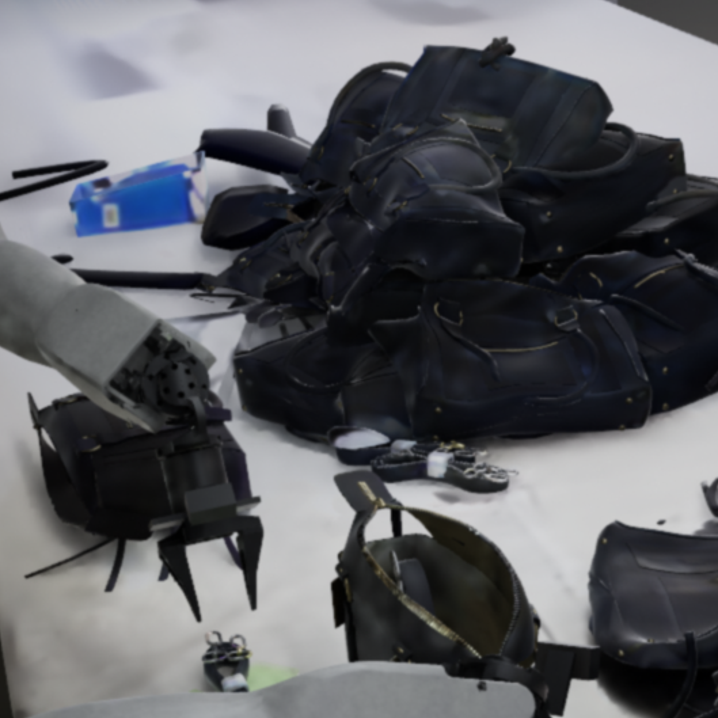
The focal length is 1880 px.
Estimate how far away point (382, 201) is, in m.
2.48
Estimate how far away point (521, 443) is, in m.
2.33
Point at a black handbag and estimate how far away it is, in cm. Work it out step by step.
Pixel: (458, 390)
Edge pixels: (392, 362), (639, 355)
Apparent size = √((639 - 392)² + (362 - 355)²) = 247 px
True size ≈ 30.5 cm
Depth = focal length × true size / apparent size = 1880 × 30.5 / 247 = 232.1 cm
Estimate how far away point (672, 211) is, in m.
2.57
